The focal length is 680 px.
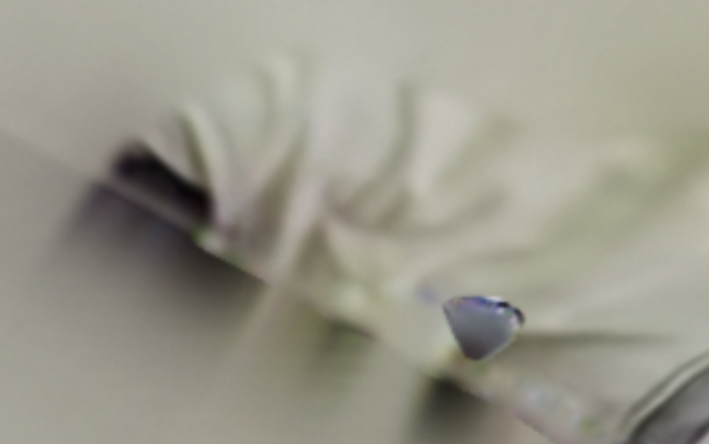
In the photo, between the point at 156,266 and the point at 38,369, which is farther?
the point at 156,266

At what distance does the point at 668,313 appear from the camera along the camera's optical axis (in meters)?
0.28

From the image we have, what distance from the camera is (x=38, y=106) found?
0.982 feet

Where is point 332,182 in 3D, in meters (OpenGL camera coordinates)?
(-0.010, 0.017, -0.282)

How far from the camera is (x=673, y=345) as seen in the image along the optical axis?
294 mm

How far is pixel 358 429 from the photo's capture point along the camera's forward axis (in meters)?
0.29

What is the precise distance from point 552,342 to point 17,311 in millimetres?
229

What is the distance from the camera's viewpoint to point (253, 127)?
0.27 metres

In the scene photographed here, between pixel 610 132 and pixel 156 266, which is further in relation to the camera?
pixel 156 266

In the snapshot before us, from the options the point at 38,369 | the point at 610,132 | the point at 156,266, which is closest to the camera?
the point at 610,132

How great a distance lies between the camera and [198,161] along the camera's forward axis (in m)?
0.29

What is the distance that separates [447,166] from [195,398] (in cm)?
14.0

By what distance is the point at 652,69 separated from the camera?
0.20 metres

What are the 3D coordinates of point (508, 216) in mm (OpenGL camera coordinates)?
(56, 3, -268)

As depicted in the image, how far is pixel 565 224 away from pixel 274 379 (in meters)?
0.13

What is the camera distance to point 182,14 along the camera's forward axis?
24.1 centimetres

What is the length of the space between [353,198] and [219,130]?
63 mm

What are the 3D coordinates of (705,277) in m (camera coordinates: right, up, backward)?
(0.121, -0.019, -0.264)

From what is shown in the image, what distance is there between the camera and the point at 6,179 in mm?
294

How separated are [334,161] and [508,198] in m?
0.07

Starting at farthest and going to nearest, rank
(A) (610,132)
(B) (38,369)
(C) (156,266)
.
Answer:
(C) (156,266), (B) (38,369), (A) (610,132)
